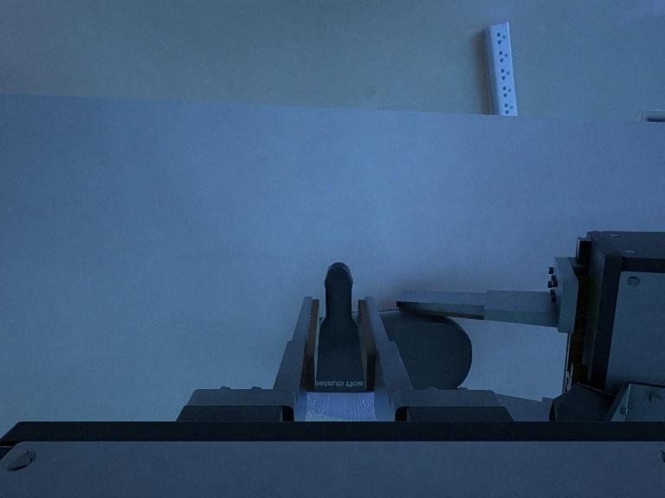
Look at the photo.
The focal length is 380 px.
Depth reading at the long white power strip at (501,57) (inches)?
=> 35.0
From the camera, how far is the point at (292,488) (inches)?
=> 2.5
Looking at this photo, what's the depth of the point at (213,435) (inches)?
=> 3.0
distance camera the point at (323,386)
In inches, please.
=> 7.5
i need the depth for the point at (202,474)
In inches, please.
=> 2.6
